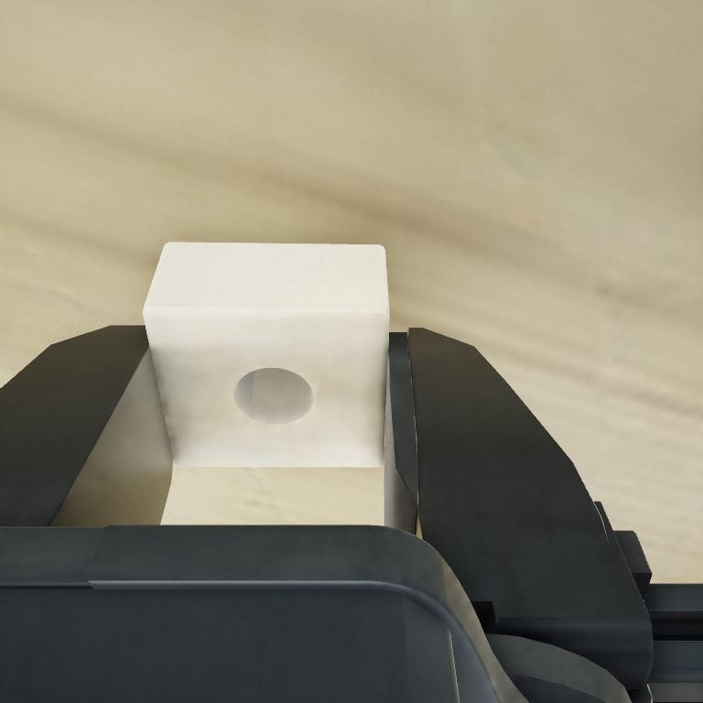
**distance camera the square white block @ (251, 360)**
Roughly 0.093 m

**i need the depth for the point at (569, 444)**
Roughly 0.158 m

**Quick sanity check: the point at (342, 27) more than 0.077 m out from the camera?**
Yes

**please estimate depth for the point at (12, 62)**
Roughly 0.108 m

**Depth reading at the point at (262, 37)?**
Roughly 0.105 m

